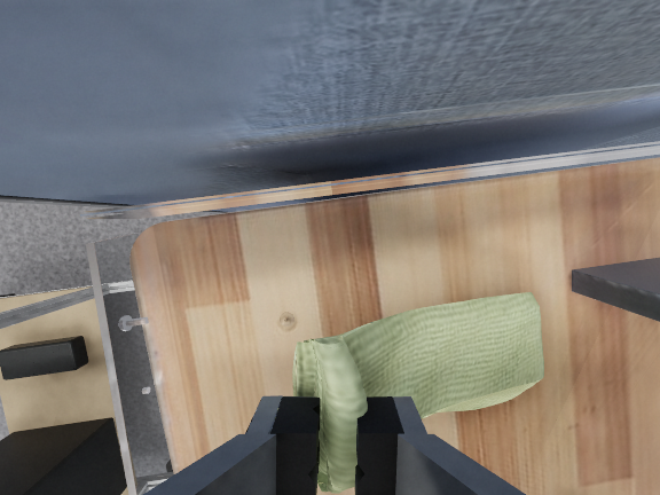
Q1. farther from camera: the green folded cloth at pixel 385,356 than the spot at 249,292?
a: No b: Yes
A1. a

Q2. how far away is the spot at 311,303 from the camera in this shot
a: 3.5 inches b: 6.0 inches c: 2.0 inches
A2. b

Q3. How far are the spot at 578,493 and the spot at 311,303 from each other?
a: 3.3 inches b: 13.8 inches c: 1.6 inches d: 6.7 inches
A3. d

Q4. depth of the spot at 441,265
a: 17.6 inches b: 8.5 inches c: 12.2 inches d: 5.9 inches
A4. d

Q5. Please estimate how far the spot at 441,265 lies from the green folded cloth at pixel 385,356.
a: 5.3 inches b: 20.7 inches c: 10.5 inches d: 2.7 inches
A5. d

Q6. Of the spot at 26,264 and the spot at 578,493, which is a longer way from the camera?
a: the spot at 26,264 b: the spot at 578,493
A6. a

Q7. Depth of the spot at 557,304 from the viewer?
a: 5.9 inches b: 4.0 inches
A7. a

